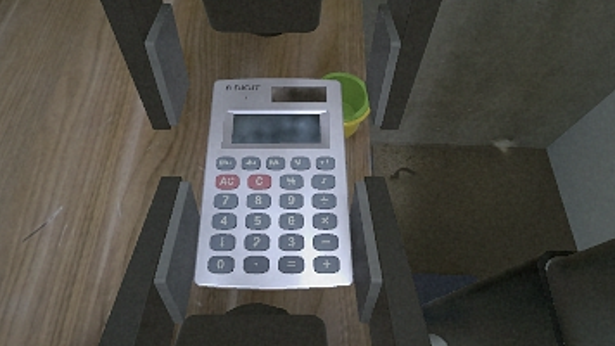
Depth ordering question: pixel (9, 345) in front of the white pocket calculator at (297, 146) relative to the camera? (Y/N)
N
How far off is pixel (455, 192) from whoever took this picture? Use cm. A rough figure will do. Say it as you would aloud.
one hundred twenty-nine centimetres
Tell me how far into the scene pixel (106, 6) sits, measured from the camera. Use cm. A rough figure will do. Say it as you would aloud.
eleven centimetres
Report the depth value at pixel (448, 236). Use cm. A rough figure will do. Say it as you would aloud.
one hundred twenty-three centimetres
